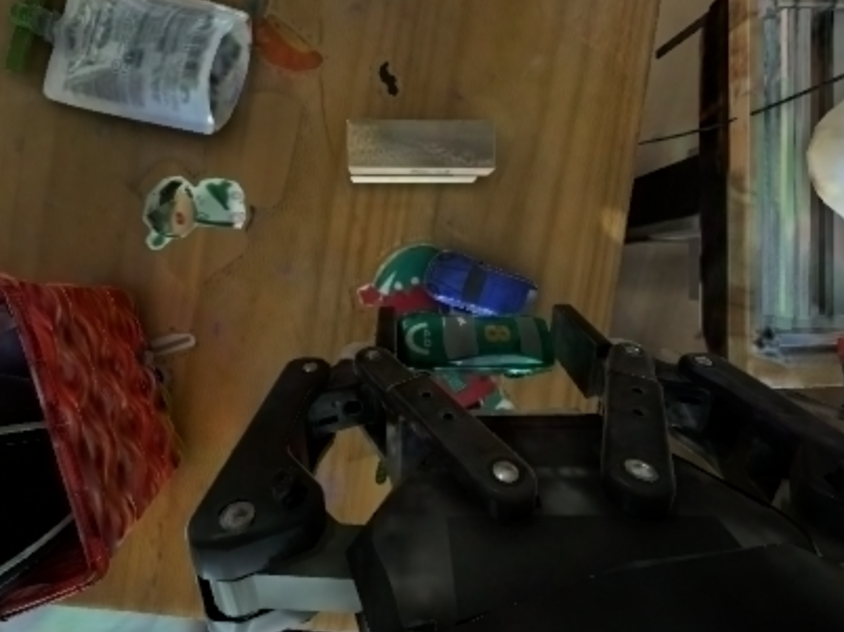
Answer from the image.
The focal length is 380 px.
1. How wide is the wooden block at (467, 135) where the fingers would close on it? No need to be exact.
The wooden block at (467, 135): about 3 centimetres.
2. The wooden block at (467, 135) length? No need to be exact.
Looks like 8 centimetres.
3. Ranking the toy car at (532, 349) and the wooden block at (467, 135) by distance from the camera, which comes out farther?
The wooden block.
